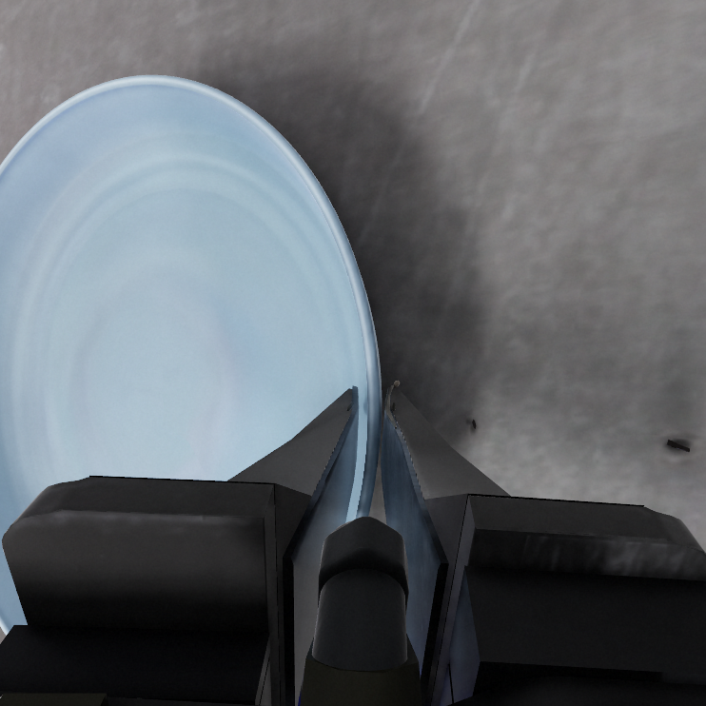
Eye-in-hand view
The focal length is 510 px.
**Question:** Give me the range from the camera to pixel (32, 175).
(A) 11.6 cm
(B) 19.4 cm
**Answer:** (B) 19.4 cm

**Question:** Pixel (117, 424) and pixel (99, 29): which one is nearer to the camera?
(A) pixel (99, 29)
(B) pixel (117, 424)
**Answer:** (B) pixel (117, 424)

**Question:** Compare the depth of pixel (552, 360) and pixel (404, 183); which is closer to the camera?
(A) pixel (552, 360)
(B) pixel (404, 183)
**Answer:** (A) pixel (552, 360)

